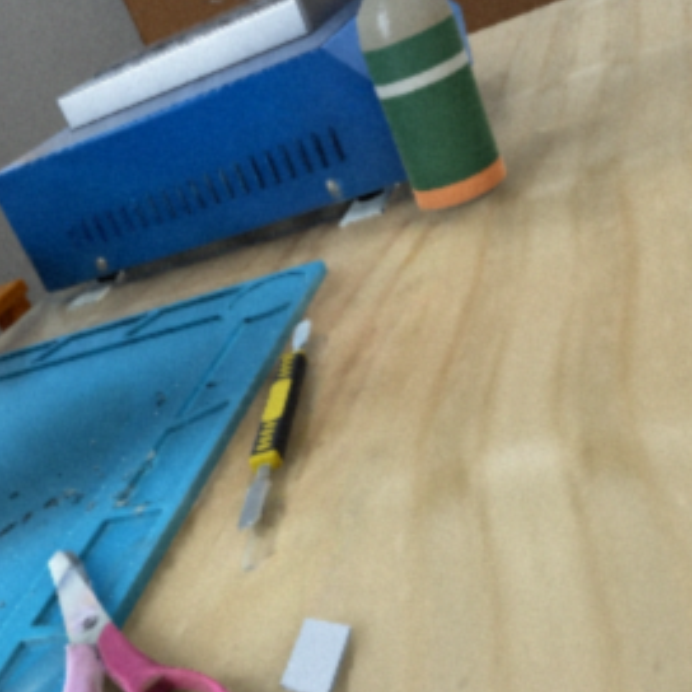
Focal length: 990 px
quick q: the blue machine near (253, 136) under 100 cm from the cam? yes
How far into the scene is the small rectangular block near (332, 642), counting from the camera? Reply in plain English. 23.4 cm from the camera.
Camera distance of pixel (36, 466)? Reply in plain English. Looks like 40.3 cm.
For my depth test, please say which of pixel (146, 410) and pixel (57, 563) is the farther object. Reply in plain English. Pixel (146, 410) is the more distant one.
How far off is pixel (146, 410) from the small rectangular block near (332, 642)? Reply in plain English. Around 20.0 cm, point to point.
From the camera, how far is pixel (31, 354)? Reply in plain English. 55.6 cm or so.
